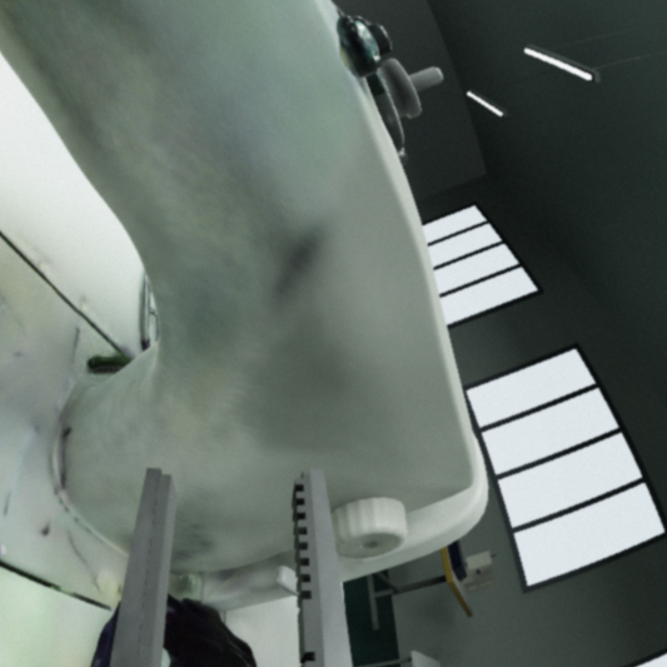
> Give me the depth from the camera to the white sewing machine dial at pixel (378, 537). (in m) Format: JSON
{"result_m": 0.224}
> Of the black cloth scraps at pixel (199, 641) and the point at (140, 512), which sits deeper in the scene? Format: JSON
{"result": "black cloth scraps at pixel (199, 641)"}
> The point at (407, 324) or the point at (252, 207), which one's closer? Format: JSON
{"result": "point at (252, 207)"}
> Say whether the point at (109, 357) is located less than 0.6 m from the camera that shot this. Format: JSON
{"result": true}
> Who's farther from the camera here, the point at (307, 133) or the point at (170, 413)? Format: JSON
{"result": "point at (170, 413)"}
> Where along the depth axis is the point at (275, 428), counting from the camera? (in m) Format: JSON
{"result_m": 0.184}
